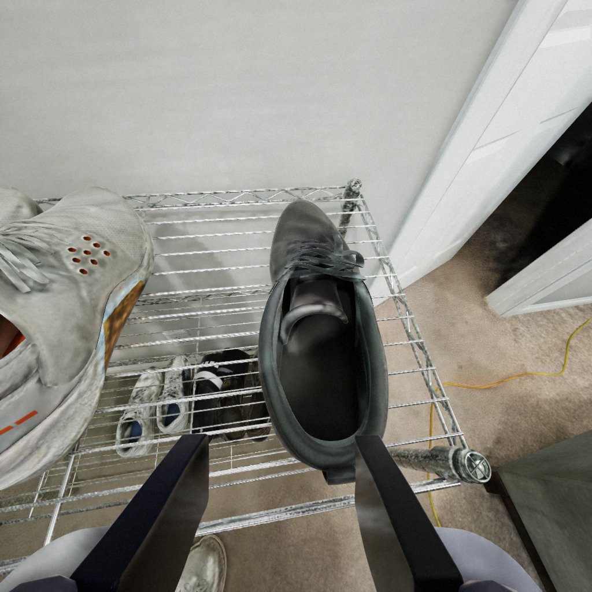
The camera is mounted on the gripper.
Prompt: What's the distance to the dark sneaker @ (319, 288) from the camera position? (Unit: millimeters)
Response: 202

Prompt: How much more distant than the surface at (145, 30) is the grey white sneaker @ (214, 581)? (Unit: millimeters)
Response: 434

Prompt: What is the distance between the camera and the surface at (103, 369)? (Unit: millimeters)
Response: 216

Prompt: Work out how far the surface at (348, 14) is from the camera's viewpoint. (Unit: millimeters)
Response: 279

Prompt: Find the distance between the dark sneaker @ (319, 288) and the grey white sneaker @ (214, 581). (Unit: millimeters)
Response: 1009

Prompt: Estimate how far from the lens the metal wire shoe rack @ (432, 460) is. (Unit: millimeters)
Response: 226

